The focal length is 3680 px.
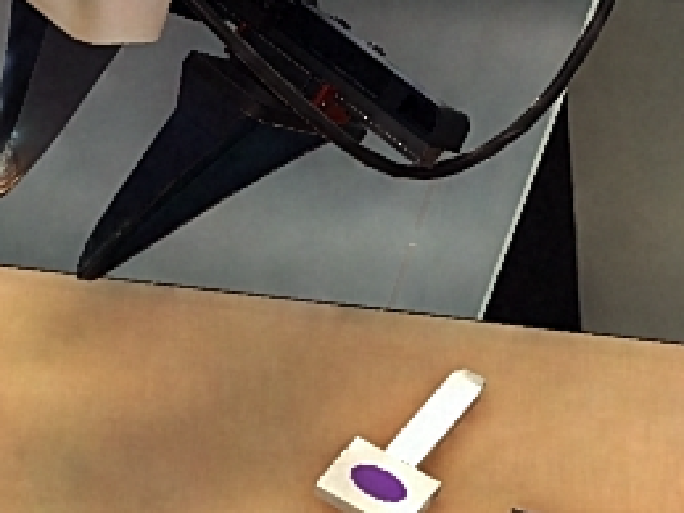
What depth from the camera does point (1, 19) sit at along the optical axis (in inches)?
57.20

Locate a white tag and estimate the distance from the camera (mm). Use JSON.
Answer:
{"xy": [381, 477], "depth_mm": 1028}

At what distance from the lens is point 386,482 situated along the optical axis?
1.027m

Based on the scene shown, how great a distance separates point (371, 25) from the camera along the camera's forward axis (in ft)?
4.776

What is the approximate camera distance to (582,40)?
986mm

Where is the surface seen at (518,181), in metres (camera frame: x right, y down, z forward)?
(0.073, -0.031, 1.532)

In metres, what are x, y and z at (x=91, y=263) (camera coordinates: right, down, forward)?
(-0.068, 0.002, 0.998)

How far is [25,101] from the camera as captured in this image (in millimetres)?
1008

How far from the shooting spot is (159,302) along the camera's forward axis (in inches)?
42.18

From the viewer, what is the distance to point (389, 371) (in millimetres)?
1063

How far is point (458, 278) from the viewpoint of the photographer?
1.572m
